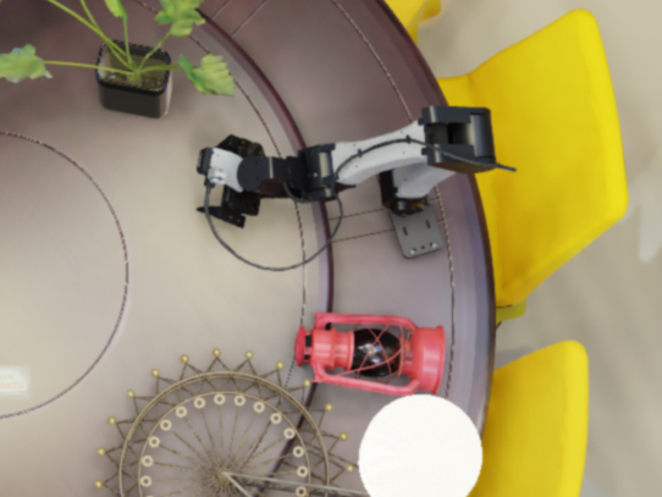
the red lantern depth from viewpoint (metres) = 4.4
